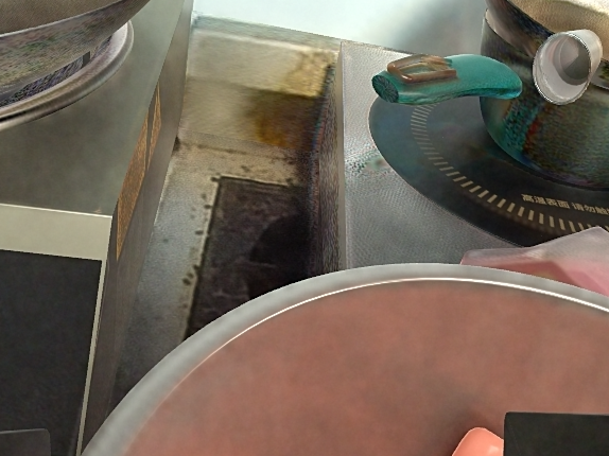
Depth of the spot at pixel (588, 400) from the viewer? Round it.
26 centimeters
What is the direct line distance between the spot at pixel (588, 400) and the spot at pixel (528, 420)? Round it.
17 centimeters
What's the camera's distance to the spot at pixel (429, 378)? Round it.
27 centimeters
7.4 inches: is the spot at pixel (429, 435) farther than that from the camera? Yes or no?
yes
